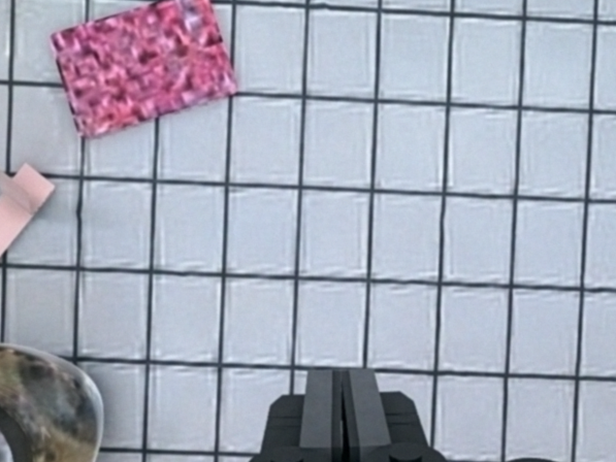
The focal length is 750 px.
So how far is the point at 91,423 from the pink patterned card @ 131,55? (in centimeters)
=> Approx. 18.4 centimeters
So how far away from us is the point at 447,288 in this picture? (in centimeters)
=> Approx. 39.1 centimeters
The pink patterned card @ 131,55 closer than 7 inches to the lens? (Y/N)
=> N
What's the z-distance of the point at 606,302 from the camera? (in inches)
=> Approx. 15.4 inches
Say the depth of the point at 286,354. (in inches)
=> Approx. 15.4 inches
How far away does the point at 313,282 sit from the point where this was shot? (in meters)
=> Approx. 0.391 meters
